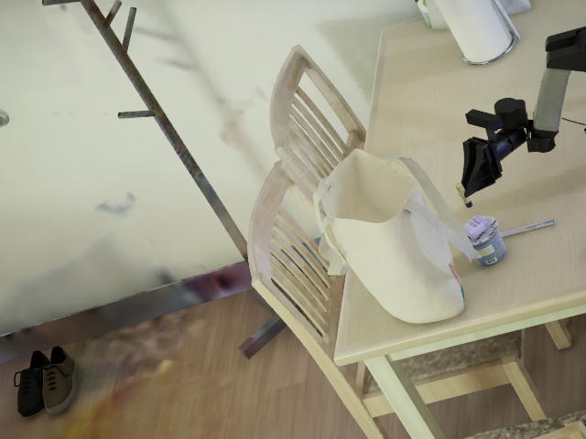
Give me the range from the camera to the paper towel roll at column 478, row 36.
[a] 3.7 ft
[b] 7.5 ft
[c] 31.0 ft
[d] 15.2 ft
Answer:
d
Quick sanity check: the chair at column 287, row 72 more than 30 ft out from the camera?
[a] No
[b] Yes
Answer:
a
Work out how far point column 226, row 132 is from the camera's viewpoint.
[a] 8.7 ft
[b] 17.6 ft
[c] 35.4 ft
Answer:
b
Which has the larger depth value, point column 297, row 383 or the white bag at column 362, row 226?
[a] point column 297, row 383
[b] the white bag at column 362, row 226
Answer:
a
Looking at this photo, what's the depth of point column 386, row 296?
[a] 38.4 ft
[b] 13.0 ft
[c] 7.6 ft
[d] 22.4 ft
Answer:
b
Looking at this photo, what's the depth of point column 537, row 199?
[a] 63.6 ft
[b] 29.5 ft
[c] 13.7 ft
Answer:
c
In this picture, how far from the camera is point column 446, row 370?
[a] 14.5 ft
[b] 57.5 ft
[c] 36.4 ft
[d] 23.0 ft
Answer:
a
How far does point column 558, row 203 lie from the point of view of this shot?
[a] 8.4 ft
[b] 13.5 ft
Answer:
b
